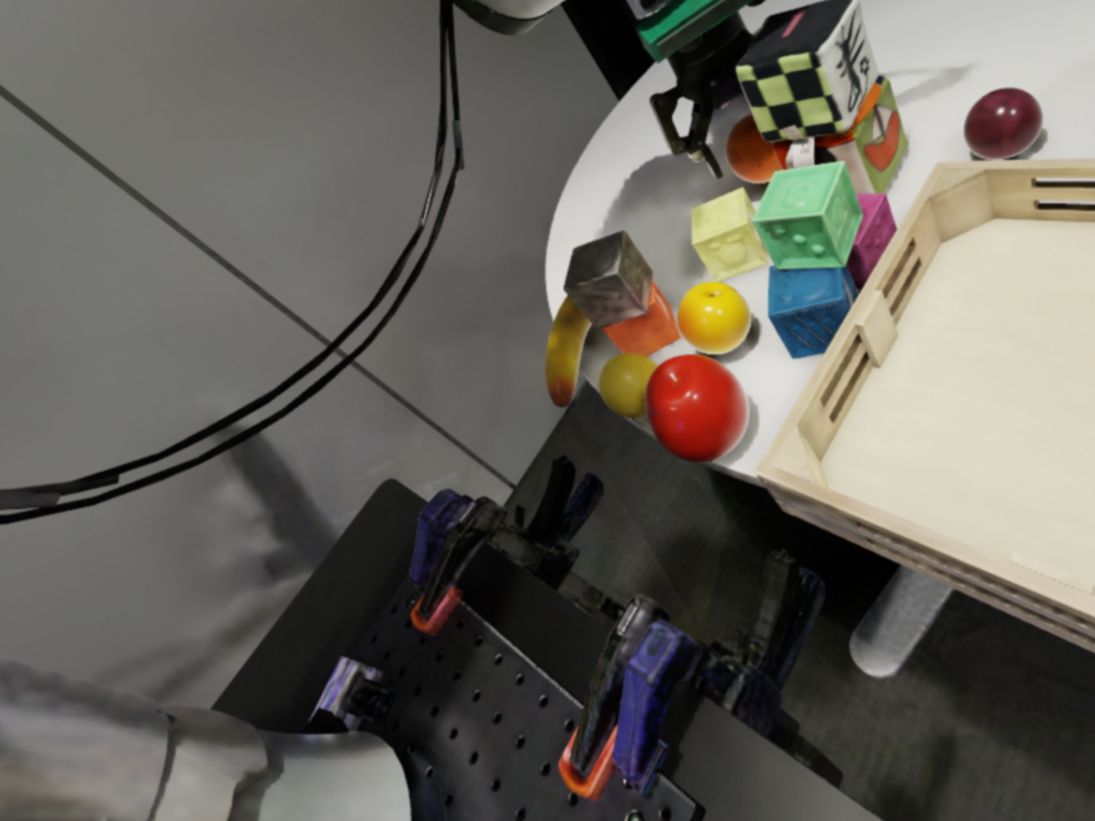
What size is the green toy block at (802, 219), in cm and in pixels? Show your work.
True size: about 8.5 cm
Endpoints: (754, 226), (861, 211)
Apparent size = sqrt((861 - 754)^2 + (226 - 211)^2) = 108 px
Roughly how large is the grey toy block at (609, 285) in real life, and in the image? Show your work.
True size: about 7.5 cm
Endpoints: (594, 240), (622, 321)
Apparent size = sqrt((622 - 594)^2 + (321 - 240)^2) = 86 px
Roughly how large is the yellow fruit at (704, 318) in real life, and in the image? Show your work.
True size: about 5.9 cm
Endpoints: (677, 318), (750, 318)
Apparent size = 750 - 677 = 73 px
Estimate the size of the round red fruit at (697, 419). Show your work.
True size: about 7.8 cm
Endpoints: (697, 354), (697, 461)
Apparent size = 461 - 354 = 107 px
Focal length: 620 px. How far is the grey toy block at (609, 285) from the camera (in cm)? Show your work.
Distance = focal length * true size / apparent size = 620 * 7.5 / 86 = 54.1 cm
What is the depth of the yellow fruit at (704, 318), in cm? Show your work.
Distance = focal length * true size / apparent size = 620 * 5.9 / 73 = 50.1 cm
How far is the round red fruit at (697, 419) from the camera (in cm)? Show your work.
Distance = focal length * true size / apparent size = 620 * 7.8 / 107 = 45.2 cm
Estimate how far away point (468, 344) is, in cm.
148.2
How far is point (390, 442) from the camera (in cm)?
137.8
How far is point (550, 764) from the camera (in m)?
0.363
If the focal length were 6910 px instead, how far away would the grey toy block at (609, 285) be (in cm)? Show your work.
Distance = focal length * true size / apparent size = 6910 * 7.5 / 86 = 602.6 cm
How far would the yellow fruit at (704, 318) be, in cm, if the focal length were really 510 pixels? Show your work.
Distance = focal length * true size / apparent size = 510 * 5.9 / 73 = 41.2 cm
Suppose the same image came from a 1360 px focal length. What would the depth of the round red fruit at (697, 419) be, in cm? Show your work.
Distance = focal length * true size / apparent size = 1360 * 7.8 / 107 = 99.1 cm
